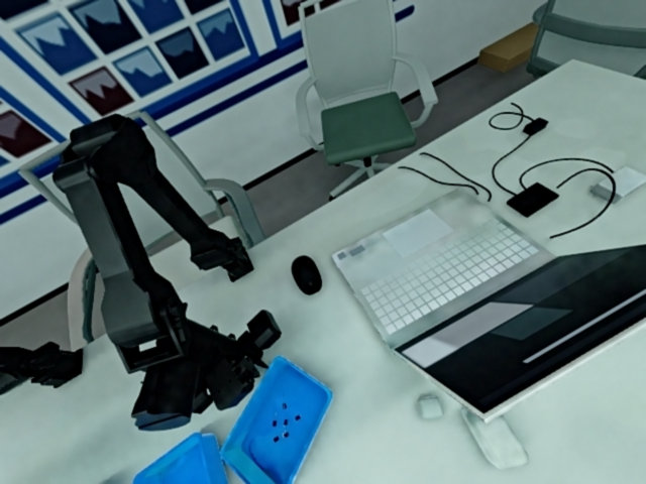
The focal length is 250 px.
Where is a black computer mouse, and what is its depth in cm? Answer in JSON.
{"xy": [307, 282], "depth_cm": 54.8}
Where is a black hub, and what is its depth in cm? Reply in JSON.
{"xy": [538, 202], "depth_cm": 54.3}
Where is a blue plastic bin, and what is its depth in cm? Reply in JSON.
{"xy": [261, 405], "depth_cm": 46.0}
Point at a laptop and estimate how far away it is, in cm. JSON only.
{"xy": [453, 332], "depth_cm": 37.9}
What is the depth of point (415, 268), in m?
0.52
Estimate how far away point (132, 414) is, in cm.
26.2
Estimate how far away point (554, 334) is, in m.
0.26
